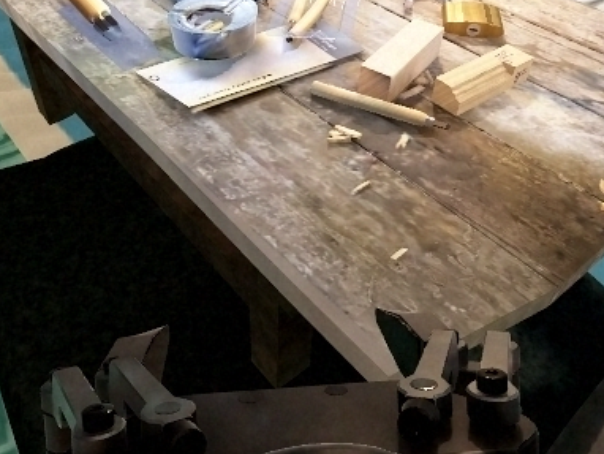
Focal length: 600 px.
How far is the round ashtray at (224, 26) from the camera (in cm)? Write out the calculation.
Physical size ≈ 8.1 cm
Edge pixels: (170, 26), (255, 26)
Size in pixels = 255 − 170 = 85 px
Distance from the camera = focal length × physical size / size in pixels = 600 × 8.1 / 85 = 57.2 cm
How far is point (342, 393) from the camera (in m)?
0.14
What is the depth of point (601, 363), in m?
0.64
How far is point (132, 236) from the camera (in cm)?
75.5
